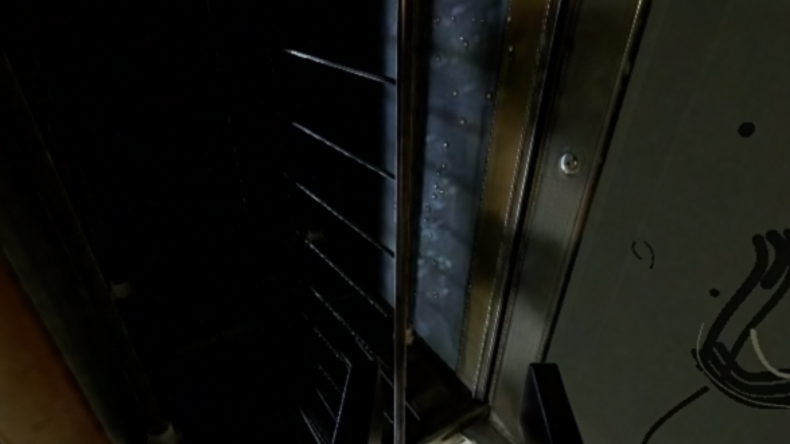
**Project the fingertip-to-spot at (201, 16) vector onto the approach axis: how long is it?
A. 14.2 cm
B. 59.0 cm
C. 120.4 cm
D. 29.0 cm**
D. 29.0 cm

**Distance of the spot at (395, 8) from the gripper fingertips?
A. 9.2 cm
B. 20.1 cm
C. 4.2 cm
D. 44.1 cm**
B. 20.1 cm

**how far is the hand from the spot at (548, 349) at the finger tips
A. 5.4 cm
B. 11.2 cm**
B. 11.2 cm

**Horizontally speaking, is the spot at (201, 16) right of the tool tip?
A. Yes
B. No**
B. No

